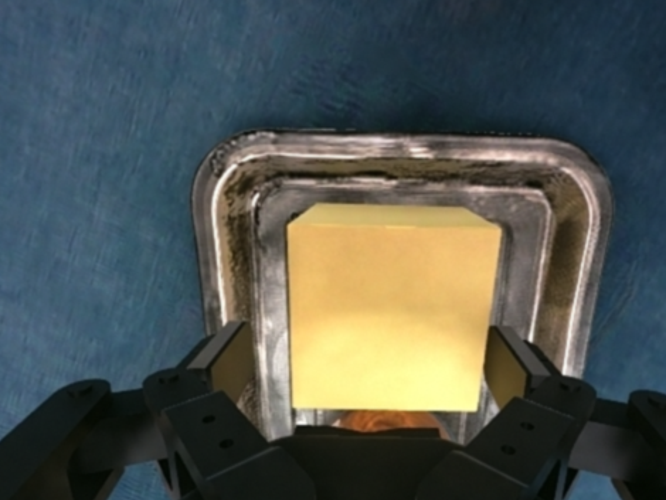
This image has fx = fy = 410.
How wide is the yellow cube, so I know how far to open the claw? -> 6.9 cm
